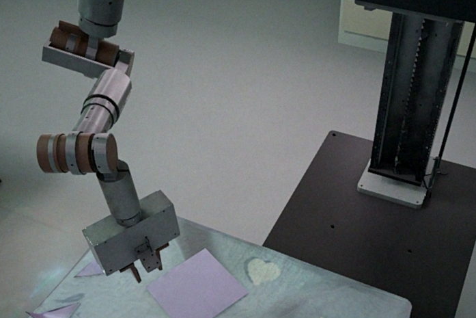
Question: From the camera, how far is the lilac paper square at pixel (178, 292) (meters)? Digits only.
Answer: 1.092

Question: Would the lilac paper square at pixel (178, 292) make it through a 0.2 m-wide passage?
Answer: yes

